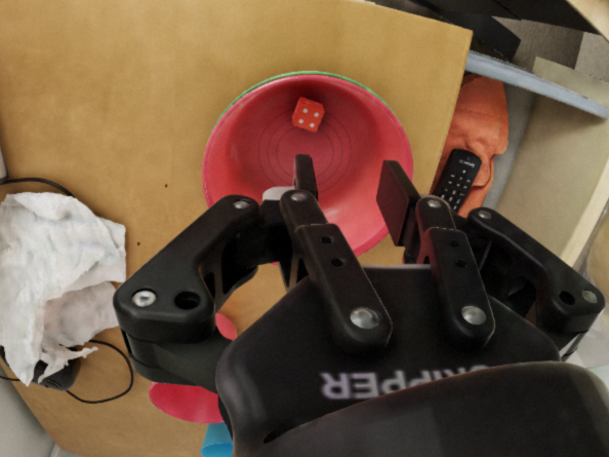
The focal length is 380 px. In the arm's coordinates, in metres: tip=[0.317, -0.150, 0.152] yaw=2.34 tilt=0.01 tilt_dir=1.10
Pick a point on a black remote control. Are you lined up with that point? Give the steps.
Black remote control: at (451, 192)
Where the gripper would land: (325, 122)
Offset right in the image ≈ 0.212 m
Offset up in the image ≈ -0.145 m
Image right, in the arm's axes = (cos(yaw), sin(yaw)) = (cos(2.34), sin(2.34)) = (-0.696, 0.718)
Image up, in the arm's axes = (-sin(yaw), cos(yaw)) = (-0.718, -0.696)
Move = offset right * image right + offset up * image up = 0.212 * (-0.696, 0.718) + (-0.145) * (-0.718, -0.696) = (-0.043, 0.253) m
Goal = tip + move = (0.317, -0.150) + (-0.043, 0.253) = (0.274, 0.103) m
Distance to move = sqrt((-0.043)^2 + 0.253^2) = 0.257 m
Lined up (within 0.02 m)? 0.257 >= 0.02, so no
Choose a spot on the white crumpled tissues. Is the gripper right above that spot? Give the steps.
White crumpled tissues: at (9, 287)
Where the gripper would land: (325, 122)
Offset right in the image ≈ -0.251 m
Offset up in the image ≈ -0.131 m
Image right, in the arm's axes = (cos(yaw), sin(yaw)) = (cos(2.34), sin(2.34)) = (-0.696, 0.718)
Image up, in the arm's axes = (-sin(yaw), cos(yaw)) = (-0.718, -0.696)
Move = offset right * image right + offset up * image up = -0.251 * (-0.696, 0.718) + (-0.131) * (-0.718, -0.696) = (0.269, -0.089) m
Goal = tip + move = (0.317, -0.150) + (0.269, -0.089) = (0.586, -0.239) m
Distance to move = sqrt(0.269^2 + (-0.089)^2) = 0.283 m
Lined up (within 0.02 m)? 0.283 >= 0.02, so no
